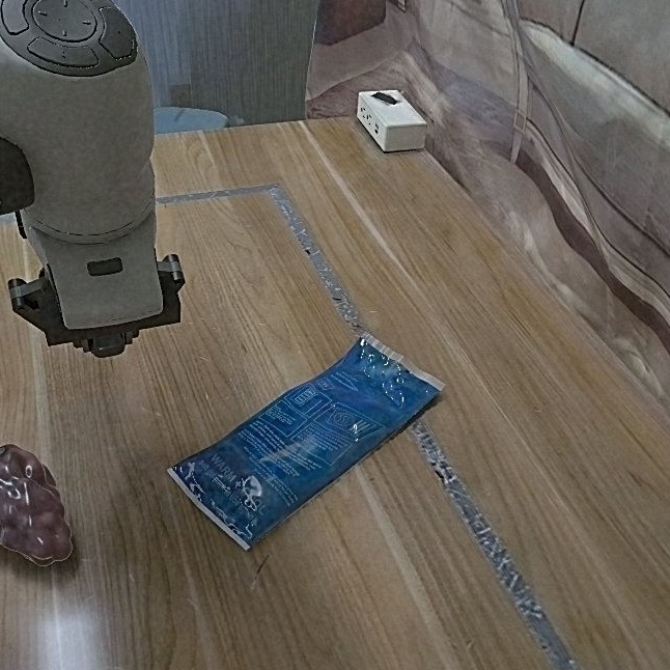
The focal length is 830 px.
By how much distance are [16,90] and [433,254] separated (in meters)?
0.737

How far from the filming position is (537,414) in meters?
0.868

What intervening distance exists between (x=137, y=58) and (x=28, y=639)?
449 mm

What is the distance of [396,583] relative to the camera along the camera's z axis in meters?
0.695

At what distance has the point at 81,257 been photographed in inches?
21.27

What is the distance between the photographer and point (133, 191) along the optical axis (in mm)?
528

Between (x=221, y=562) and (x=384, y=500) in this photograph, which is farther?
(x=384, y=500)

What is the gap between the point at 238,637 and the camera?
2.137 feet

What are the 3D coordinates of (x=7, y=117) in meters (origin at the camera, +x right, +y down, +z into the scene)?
(-0.171, -0.113, 0.448)

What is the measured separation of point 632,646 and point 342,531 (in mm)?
259

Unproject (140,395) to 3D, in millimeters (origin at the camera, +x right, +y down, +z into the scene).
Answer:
(-203, 64, 875)

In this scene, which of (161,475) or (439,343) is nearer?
(161,475)

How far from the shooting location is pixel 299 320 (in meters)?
0.987

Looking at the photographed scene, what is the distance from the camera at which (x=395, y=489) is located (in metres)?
0.780

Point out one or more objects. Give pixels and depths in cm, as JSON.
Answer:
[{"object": "purple toy grapes", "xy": [7, 483], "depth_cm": 69.7}, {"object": "white box", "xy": [387, 112], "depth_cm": 135.7}]

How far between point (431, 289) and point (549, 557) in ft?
1.370

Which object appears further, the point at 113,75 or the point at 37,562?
the point at 37,562

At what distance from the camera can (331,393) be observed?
33.79 inches
